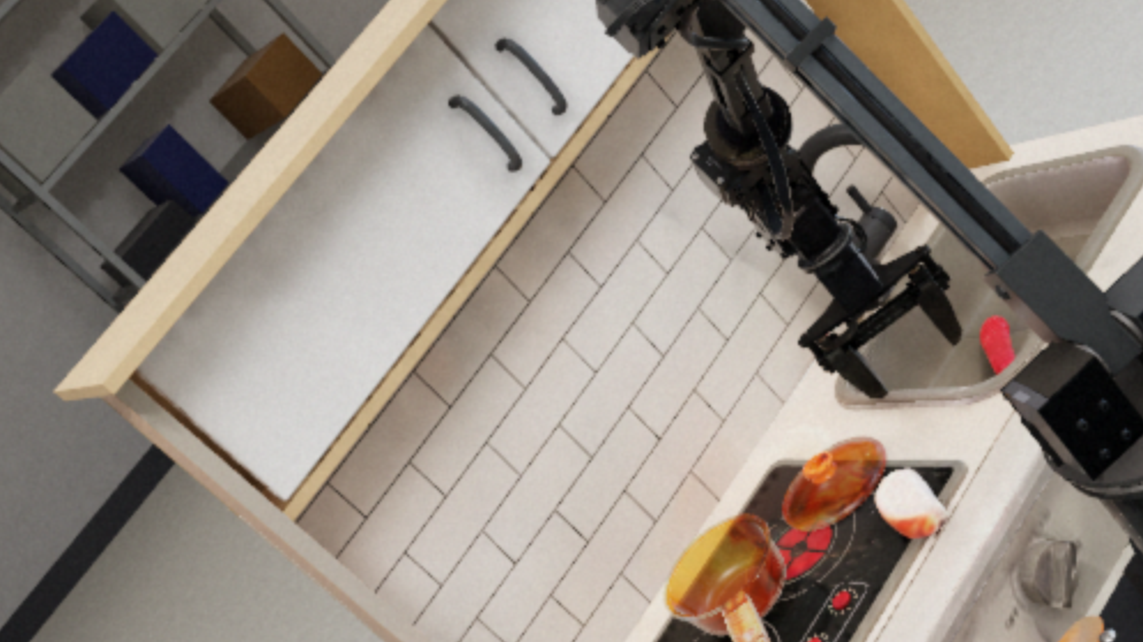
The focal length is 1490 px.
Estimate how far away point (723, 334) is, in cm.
114.7
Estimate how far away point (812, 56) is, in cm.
65.2
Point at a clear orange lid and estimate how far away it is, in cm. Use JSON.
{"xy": [817, 505], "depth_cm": 102.9}
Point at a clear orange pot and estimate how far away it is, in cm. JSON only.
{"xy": [707, 576], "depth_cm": 105.7}
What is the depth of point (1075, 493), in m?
0.953
